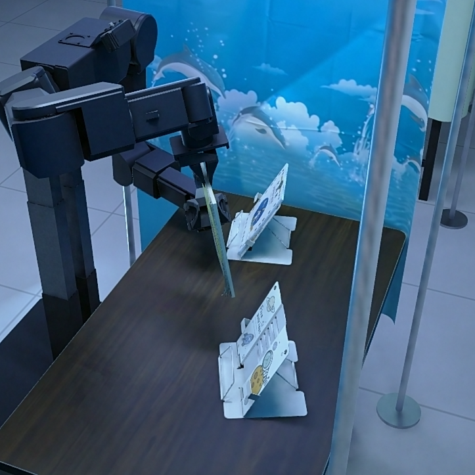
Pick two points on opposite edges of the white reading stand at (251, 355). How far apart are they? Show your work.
True size: about 17.0 cm
Endpoints: (218, 361), (295, 348)
Size in pixels = sqrt((295 - 218)^2 + (361 - 348)^2) = 78 px
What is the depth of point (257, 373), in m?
1.48
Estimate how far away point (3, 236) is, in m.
3.21
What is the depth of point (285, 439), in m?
1.43
